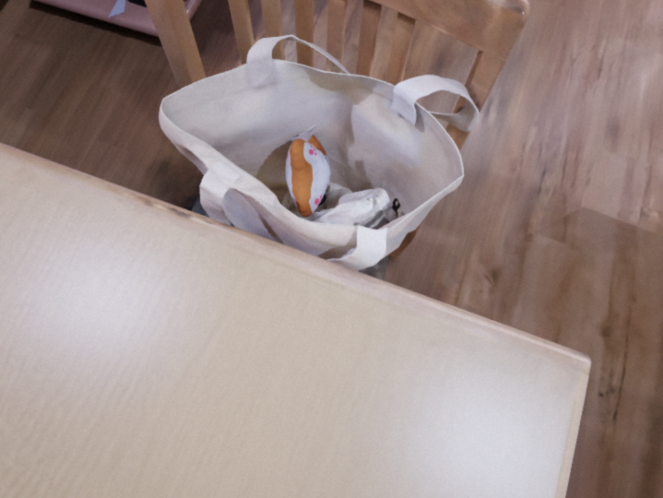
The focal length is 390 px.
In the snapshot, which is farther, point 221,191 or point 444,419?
point 221,191

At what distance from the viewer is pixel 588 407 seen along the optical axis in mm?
1082

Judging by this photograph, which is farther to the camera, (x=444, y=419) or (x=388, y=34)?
(x=388, y=34)

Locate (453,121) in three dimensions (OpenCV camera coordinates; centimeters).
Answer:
(15.3, -16.0, 49.0)

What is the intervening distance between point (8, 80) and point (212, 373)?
5.298 ft

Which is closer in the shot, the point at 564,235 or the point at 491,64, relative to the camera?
the point at 491,64

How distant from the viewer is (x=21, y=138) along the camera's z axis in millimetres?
1315

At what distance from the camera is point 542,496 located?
351 millimetres

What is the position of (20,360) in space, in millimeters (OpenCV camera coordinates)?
(-310, 111, 385)

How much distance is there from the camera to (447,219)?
1.23 m

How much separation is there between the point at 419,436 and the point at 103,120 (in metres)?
1.44

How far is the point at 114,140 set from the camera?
131.1cm

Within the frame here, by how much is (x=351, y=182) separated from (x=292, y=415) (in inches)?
16.16

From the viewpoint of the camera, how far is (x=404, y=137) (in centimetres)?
47.5

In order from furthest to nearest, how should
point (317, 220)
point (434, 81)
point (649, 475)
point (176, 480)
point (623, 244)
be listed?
1. point (623, 244)
2. point (649, 475)
3. point (317, 220)
4. point (434, 81)
5. point (176, 480)

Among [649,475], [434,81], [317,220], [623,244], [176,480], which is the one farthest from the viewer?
[623,244]

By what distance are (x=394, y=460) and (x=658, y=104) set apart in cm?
158.5

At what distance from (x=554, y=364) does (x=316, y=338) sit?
0.762 ft

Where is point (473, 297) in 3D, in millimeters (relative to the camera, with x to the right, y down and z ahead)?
(422, 144, 1163)

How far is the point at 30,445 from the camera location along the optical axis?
36.4 centimetres

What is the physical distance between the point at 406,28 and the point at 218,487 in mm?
526

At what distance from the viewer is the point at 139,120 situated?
133.0 centimetres

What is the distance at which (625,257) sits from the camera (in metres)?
1.19
